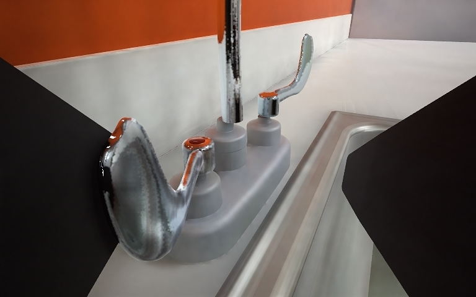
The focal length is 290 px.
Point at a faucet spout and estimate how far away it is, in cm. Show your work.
Position in the image: (229, 82)
Edge pixels: (218, 61), (240, 61)
Span in the image = 240 - 218 = 22 px
Actual span ≈ 1.4 cm
Distance from the camera = focal length * actual span / span in the image = 290 * 1.4 / 22 = 18.5 cm
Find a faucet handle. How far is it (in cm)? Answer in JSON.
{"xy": [266, 110], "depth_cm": 23.8}
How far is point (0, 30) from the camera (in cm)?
15.7
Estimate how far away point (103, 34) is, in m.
0.21
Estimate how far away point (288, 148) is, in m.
0.25
